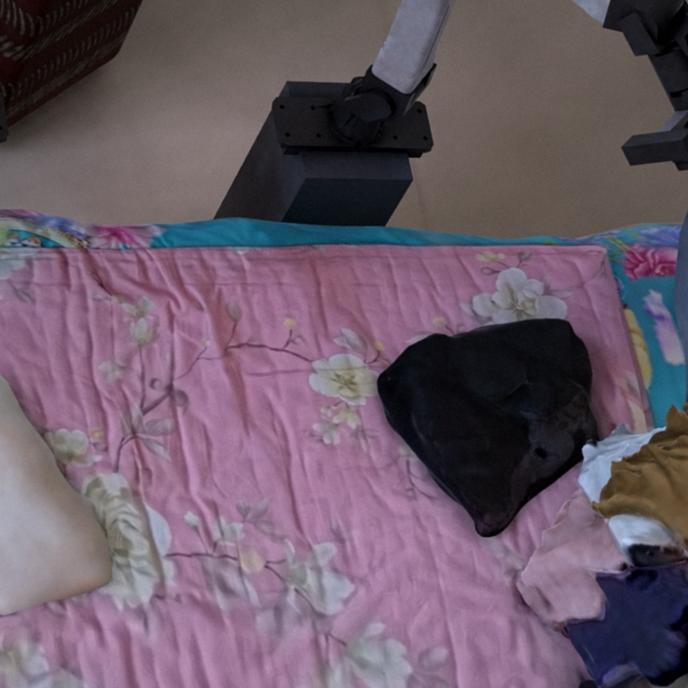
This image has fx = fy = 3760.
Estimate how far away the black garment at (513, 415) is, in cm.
444.2
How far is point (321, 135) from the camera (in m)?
4.571
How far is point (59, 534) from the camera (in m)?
4.151
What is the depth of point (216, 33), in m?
5.266
